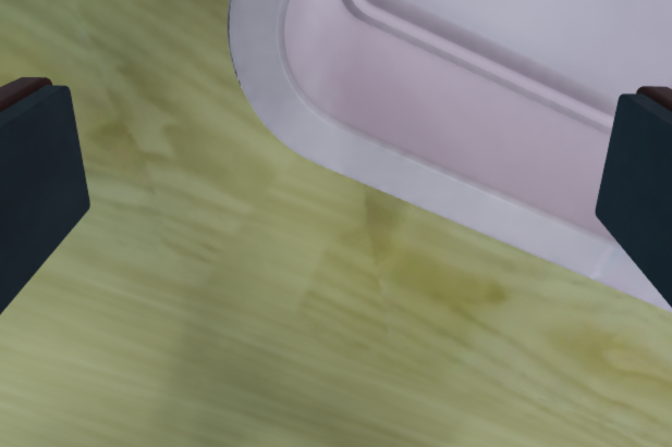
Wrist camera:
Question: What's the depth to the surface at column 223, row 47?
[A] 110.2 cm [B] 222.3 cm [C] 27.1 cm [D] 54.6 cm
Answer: [C] 27.1 cm

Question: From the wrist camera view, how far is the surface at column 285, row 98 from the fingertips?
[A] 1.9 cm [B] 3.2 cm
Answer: [B] 3.2 cm

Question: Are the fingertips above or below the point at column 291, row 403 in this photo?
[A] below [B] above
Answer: [B] above

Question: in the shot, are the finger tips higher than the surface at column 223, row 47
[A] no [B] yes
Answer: [A] no

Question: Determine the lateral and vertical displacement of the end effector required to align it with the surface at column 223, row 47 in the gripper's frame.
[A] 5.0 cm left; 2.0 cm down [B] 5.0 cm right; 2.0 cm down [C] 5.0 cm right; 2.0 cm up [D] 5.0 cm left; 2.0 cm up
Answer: [A] 5.0 cm left; 2.0 cm down

